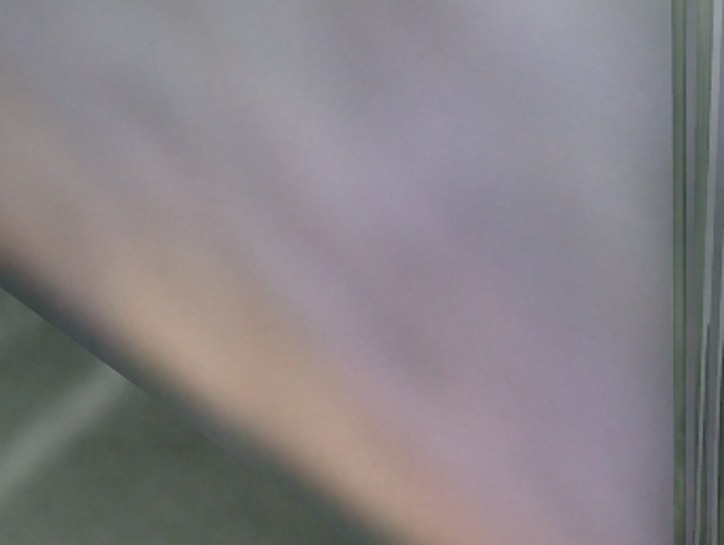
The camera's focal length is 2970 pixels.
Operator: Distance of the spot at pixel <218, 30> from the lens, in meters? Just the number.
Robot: 2.2
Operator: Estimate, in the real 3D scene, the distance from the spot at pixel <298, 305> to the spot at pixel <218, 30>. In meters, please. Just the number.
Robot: 0.3
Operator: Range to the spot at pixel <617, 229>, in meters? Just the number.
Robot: 2.0
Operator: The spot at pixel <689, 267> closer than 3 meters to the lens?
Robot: yes
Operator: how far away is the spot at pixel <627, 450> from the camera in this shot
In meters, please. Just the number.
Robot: 2.2
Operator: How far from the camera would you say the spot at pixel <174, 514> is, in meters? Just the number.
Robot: 3.5
